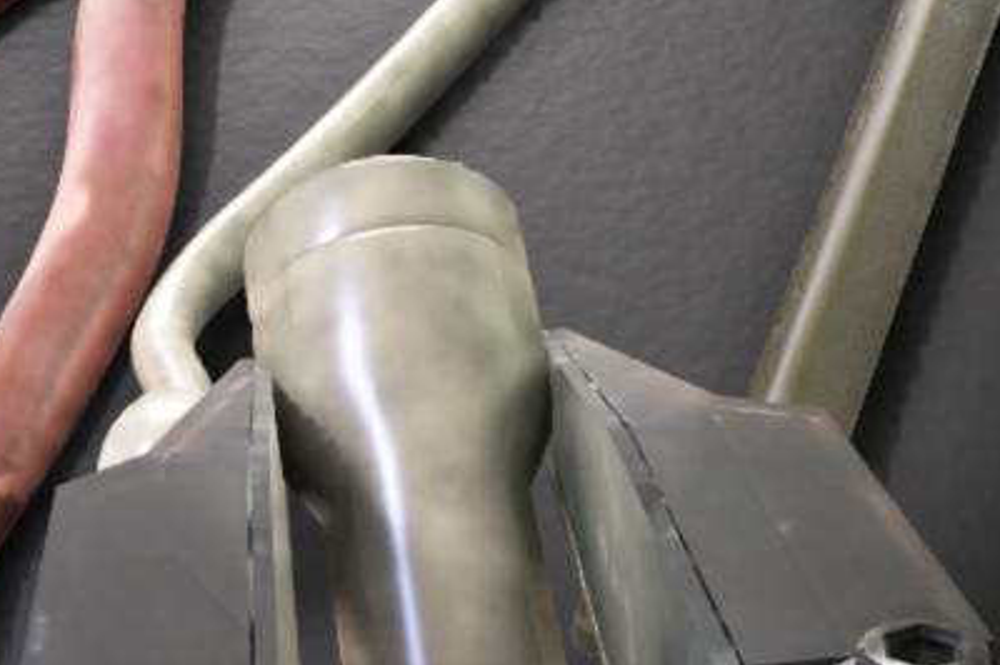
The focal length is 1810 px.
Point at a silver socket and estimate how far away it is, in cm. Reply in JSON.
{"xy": [436, 591], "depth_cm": 11.6}
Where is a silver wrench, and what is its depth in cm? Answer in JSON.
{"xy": [171, 373], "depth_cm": 20.1}
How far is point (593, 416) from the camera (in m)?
0.109
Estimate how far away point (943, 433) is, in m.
0.207
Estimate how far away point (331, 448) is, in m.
0.123
